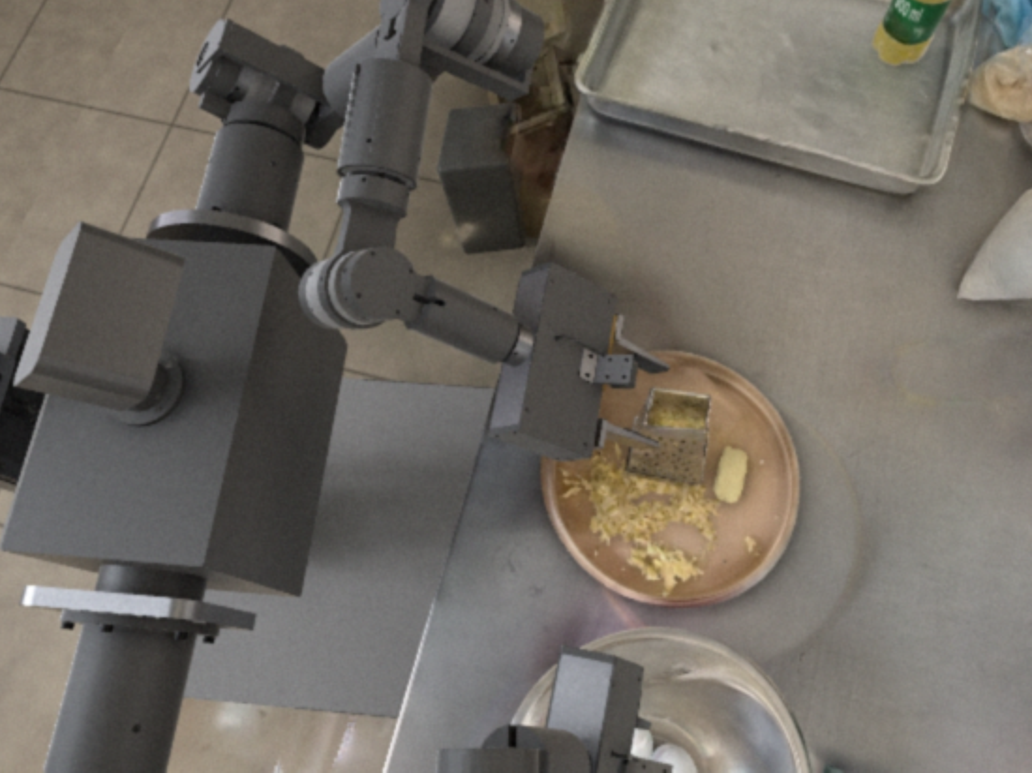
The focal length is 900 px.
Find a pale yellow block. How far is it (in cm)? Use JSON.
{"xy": [734, 458], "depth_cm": 98.8}
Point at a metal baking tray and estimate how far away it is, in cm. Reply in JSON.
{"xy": [712, 17], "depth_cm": 124.1}
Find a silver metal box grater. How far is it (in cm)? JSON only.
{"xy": [687, 439], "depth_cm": 88.1}
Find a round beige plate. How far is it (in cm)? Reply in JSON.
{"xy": [755, 430], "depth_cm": 101.2}
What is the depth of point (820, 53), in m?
1.209
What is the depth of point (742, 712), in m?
0.872
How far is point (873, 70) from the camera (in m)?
1.195
